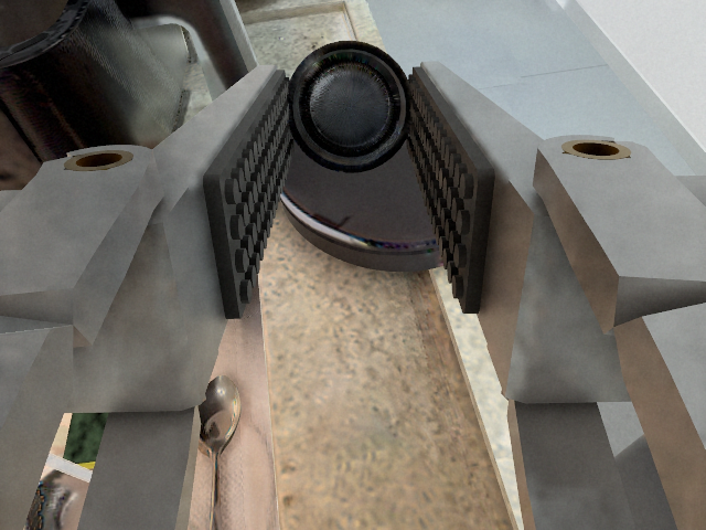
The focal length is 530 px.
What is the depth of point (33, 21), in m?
0.464
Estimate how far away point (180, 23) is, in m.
0.349
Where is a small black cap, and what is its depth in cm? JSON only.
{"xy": [365, 112], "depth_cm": 13.3}
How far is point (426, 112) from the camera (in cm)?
9.5
